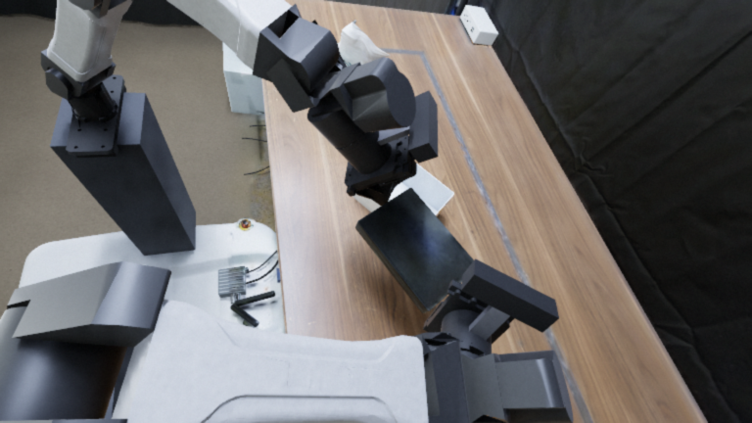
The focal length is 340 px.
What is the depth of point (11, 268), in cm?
126.9
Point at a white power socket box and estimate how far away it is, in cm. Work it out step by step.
Pixel: (476, 27)
Edges: (467, 4), (488, 44)
Apparent size = √((488 - 467)² + (44 - 4)²) = 45 px
Physical size ≈ 15.3 cm
Distance = focal length × physical size / apparent size = 340 × 15.3 / 45 = 115.6 cm
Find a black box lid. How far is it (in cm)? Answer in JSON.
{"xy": [418, 272], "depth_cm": 49.8}
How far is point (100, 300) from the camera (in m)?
0.152
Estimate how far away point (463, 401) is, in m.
0.268
